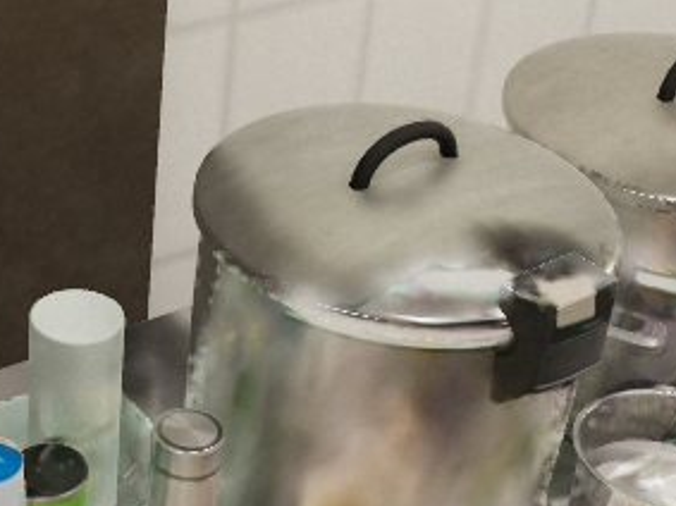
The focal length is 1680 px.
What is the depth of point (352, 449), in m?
1.481
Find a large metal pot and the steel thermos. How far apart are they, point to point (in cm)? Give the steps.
Large metal pot: pixel (419, 445), depth ≈ 147.1 cm
Steel thermos: pixel (173, 485), depth ≈ 145.2 cm
Difference in the image plane ≈ 21.8 cm
Depth difference = 147.1 - 145.2 = 1.9 cm
Distance = sqrt(difference in the image plane^2 + depth difference^2) = sqrt(21.8^2 + 1.9^2) = 21.9 cm
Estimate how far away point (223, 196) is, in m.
1.519
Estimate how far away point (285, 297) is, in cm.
142.3
